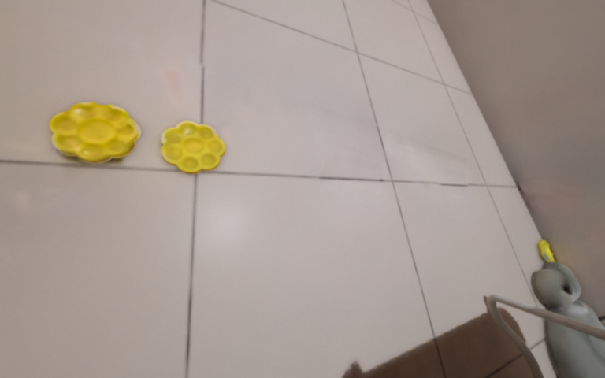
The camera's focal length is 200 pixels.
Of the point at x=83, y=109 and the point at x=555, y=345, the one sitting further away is the point at x=555, y=345.
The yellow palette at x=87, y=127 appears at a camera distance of 28 cm.
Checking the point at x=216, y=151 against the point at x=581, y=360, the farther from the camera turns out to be the point at x=581, y=360.
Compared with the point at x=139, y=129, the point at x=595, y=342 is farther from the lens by 19 cm.
